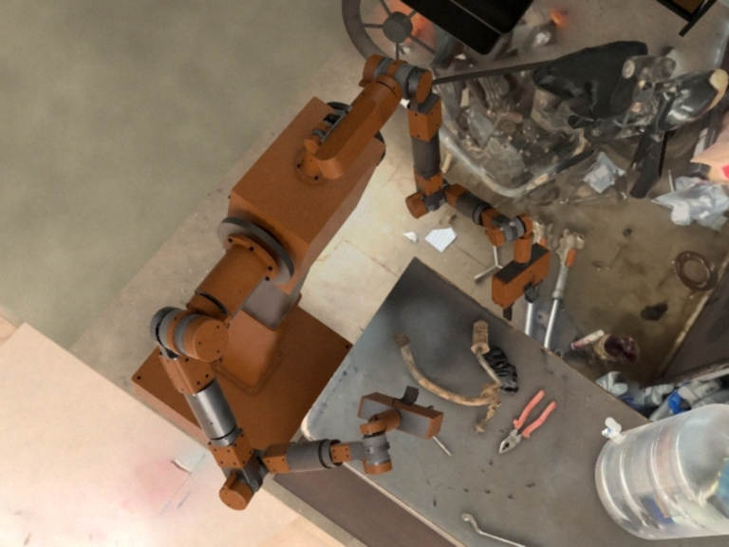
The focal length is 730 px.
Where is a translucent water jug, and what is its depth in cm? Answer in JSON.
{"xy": [666, 454], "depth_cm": 157.9}
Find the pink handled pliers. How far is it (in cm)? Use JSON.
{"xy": [514, 436], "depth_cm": 185.7}
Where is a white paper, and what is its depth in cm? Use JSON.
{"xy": [446, 236], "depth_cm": 325.6}
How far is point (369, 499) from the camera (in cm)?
208.6
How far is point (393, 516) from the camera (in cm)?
207.9
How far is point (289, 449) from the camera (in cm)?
145.5
